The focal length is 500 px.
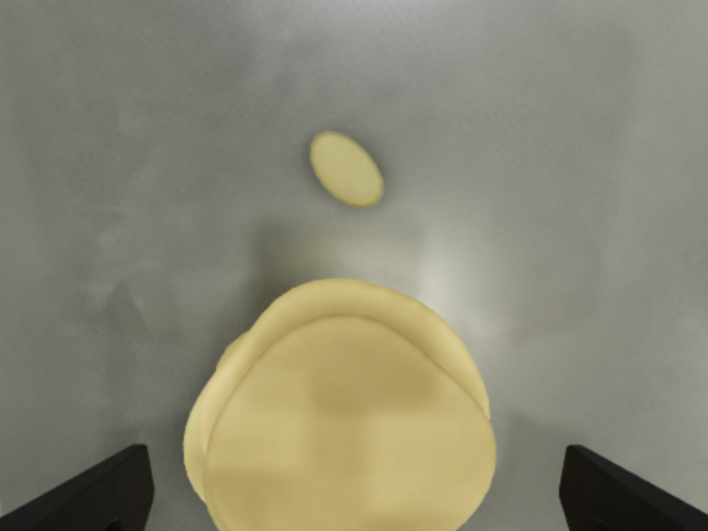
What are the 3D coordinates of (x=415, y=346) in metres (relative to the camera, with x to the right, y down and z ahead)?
(0.013, 0.018, 0.110)

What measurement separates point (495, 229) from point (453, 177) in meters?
0.02

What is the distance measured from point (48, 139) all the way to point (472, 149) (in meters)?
0.10

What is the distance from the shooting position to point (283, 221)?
0.13 metres

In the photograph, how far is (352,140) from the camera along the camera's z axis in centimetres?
11.7

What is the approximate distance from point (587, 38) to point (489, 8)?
23 mm

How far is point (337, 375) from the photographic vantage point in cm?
11.1

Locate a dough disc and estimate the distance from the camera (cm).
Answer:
[317, 420], 11.5 cm

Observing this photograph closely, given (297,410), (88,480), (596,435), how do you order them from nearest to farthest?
(88,480) < (297,410) < (596,435)

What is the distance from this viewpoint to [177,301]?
0.13m

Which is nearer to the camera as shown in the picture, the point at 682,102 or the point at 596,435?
the point at 682,102

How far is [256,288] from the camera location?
0.433ft

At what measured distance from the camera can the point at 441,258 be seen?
0.424 feet

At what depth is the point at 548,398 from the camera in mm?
143

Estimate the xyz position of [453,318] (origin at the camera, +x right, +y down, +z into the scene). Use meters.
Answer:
(0.027, 0.014, 0.135)

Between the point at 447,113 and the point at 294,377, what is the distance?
2.78 inches

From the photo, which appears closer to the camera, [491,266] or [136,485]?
[136,485]

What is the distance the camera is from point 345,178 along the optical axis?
117 millimetres
